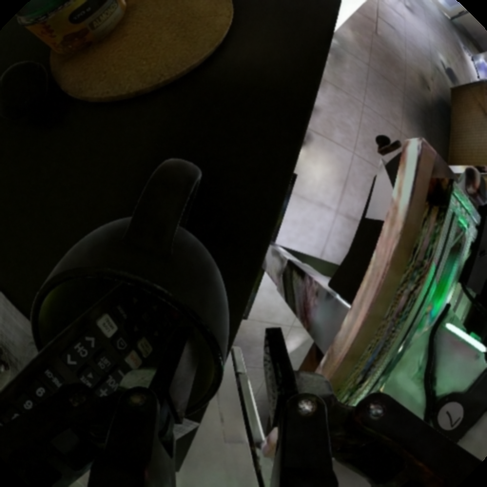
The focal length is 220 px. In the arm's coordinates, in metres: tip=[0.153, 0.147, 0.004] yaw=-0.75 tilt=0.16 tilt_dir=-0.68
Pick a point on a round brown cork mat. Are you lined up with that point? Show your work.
Round brown cork mat: at (156, 38)
Where the gripper would land: (227, 336)
Error right in the image ≈ -0.052 m
Error up in the image ≈ 0.204 m
Image right, in the arm's axes = (cos(yaw), sin(yaw)) = (cos(-0.75), sin(-0.75)) = (0.732, -0.682)
Image up, in the arm's axes = (-sin(yaw), cos(yaw)) = (0.682, 0.732)
Move = error right · image right + error up · image up = -0.052 · (0.732, -0.682) + 0.204 · (0.682, 0.732) = (0.101, 0.185) m
Target = tip + move = (0.153, 0.147) + (0.101, 0.185) = (0.254, 0.332) m
Distance to move = √(0.101² + 0.185²) = 0.211 m
Lined up (within 0.02 m)? 0.211 ≥ 0.02, so no
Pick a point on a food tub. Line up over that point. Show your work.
Food tub: at (102, 34)
Where the gripper would land: (227, 336)
Error right in the image ≈ -0.104 m
Error up in the image ≈ 0.219 m
Image right, in the arm's axes = (cos(yaw), sin(yaw)) = (cos(-0.75), sin(-0.75)) = (0.732, -0.682)
Image up, in the arm's axes = (-sin(yaw), cos(yaw)) = (0.682, 0.732)
Move = error right · image right + error up · image up = -0.104 · (0.732, -0.682) + 0.219 · (0.682, 0.732) = (0.073, 0.231) m
Target = tip + move = (0.153, 0.147) + (0.073, 0.231) = (0.226, 0.378) m
Distance to move = √(0.073² + 0.231²) = 0.242 m
Lined up before the move (within 0.02 m)? 0.242 ≥ 0.02, so no
